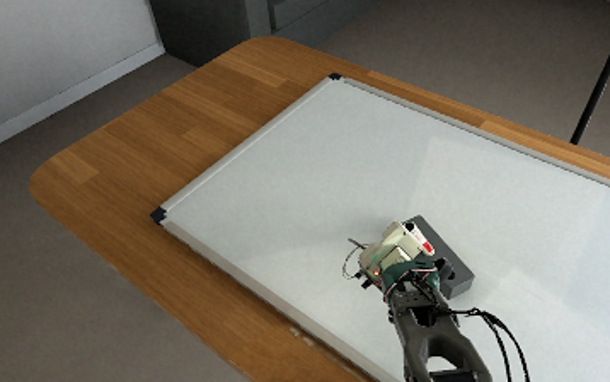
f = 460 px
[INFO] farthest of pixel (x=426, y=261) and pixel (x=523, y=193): Pixel (x=523, y=193)
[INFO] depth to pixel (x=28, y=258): 1790 millimetres
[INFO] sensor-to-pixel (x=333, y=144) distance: 990 millimetres
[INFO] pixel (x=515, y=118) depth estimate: 2162 millimetres
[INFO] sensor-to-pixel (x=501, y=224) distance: 811 millimetres
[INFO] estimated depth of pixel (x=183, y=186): 941 millimetres
